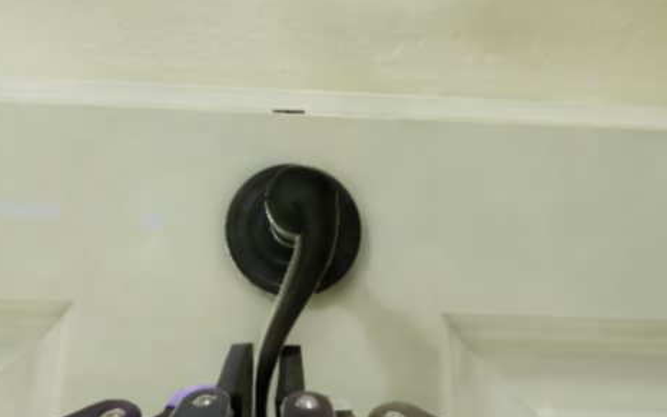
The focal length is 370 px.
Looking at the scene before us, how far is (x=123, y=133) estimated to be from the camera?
178 millimetres

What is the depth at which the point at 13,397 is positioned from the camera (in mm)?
146

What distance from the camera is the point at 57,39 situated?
0.983ft

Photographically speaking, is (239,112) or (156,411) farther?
(239,112)

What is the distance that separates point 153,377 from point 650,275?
0.799ft

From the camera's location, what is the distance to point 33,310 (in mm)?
152

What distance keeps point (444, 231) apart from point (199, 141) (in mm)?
131

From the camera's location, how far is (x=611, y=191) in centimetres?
21.0

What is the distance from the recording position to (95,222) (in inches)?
6.47

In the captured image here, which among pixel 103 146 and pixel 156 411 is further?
pixel 103 146

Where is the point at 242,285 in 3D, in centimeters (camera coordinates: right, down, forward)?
(-4.4, 3.7, 16.7)

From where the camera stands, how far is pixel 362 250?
0.595 feet

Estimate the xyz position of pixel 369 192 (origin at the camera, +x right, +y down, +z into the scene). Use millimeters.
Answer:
(17, -7, 190)

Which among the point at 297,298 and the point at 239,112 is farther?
the point at 239,112

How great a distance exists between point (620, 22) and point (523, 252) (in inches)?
12.83

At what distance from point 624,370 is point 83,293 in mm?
264

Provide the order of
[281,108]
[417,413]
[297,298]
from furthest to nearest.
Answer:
[281,108] → [297,298] → [417,413]

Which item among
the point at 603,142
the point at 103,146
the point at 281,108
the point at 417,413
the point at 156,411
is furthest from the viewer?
the point at 281,108

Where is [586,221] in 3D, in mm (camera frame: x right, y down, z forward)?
(125, 8, 203)

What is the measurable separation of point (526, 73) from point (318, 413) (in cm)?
36.1

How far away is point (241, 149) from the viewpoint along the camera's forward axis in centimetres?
18.6

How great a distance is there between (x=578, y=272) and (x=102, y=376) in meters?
0.231

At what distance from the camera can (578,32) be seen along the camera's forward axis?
1.252 ft
